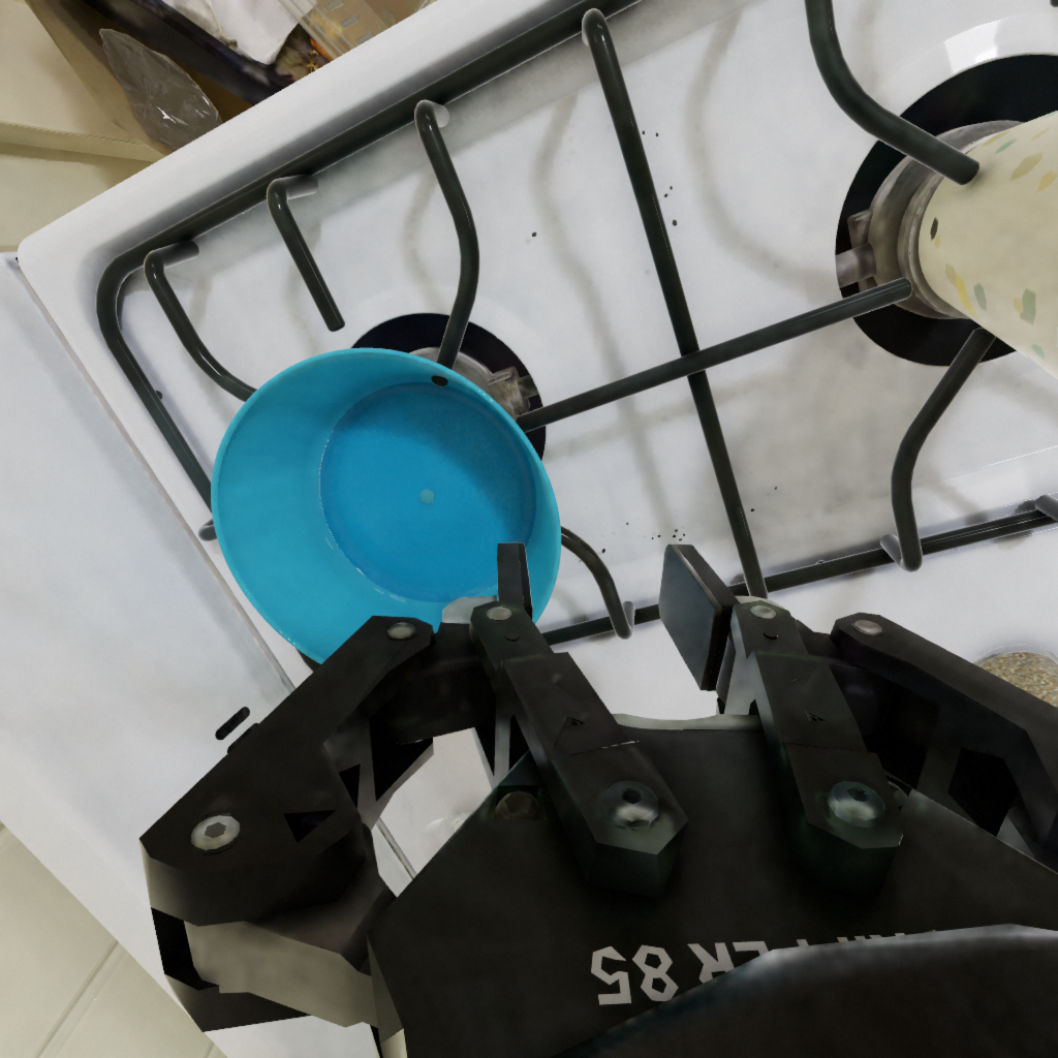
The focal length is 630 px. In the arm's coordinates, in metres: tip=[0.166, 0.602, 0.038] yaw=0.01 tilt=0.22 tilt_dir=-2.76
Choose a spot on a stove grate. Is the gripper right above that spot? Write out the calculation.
Stove grate: pixel (538, 38)
Spot straight below the gripper: (605, 432)
Gap right in the picture: about -0.035 m
Gap up in the picture: about 0.138 m
Picture right, in the arm's axes = (cos(yaw), sin(yaw)) = (cos(0.01), sin(0.01)) = (1.000, 0.010)
Picture up, in the arm's axes = (-sin(yaw), cos(yaw)) = (-0.010, 1.000)
Move = gap right * picture right + gap up * picture up = -0.035 * (1.000, 0.010) + 0.138 * (-0.010, 1.000) = (-0.036, 0.138) m
Target = tip + move = (0.166, 0.602) + (-0.036, 0.138) = (0.130, 0.740) m
Distance to move = sqrt((-0.036)^2 + 0.138^2) = 0.143 m
Lined up (within 0.02 m)? 0.143 >= 0.02, so no
